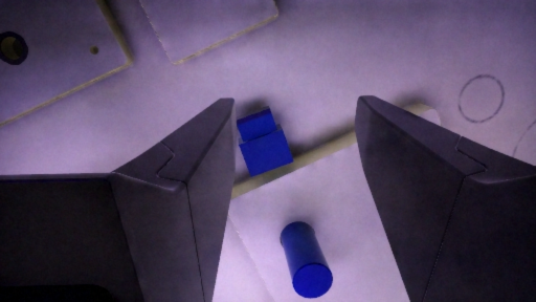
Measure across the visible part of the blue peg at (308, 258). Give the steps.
True span ≈ 1.5 cm
Edges: (288, 264), (323, 254)
Span in pixels = √((323 − 288)² + (264 − 254)²) = 36 px
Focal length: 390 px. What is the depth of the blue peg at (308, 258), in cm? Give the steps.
Depth = focal length × true span / span in pixels = 390 × 1.5 / 36 = 16.2 cm
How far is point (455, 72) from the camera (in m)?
0.187
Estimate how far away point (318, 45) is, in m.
0.178
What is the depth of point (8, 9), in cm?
15.4
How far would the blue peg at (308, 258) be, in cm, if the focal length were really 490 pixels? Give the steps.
Depth = focal length × true span / span in pixels = 490 × 1.5 / 36 = 20.4 cm
